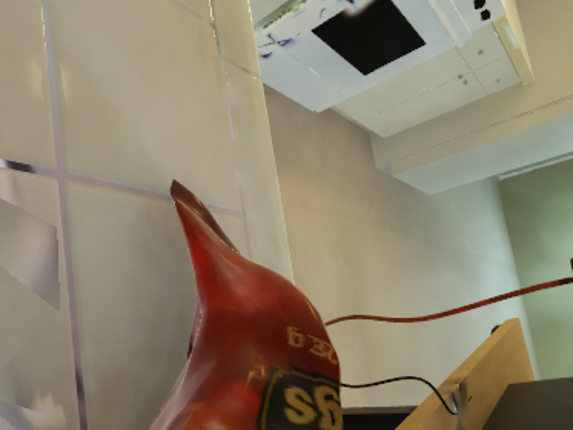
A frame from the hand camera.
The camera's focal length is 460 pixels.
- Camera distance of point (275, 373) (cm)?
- 13.0 cm
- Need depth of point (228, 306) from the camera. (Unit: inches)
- 5.9 in
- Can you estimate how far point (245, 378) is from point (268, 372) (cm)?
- 1.1 cm
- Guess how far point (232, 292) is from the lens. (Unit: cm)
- 15.5 cm
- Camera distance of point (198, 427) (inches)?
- 3.9 in
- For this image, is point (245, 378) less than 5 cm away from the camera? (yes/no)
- No
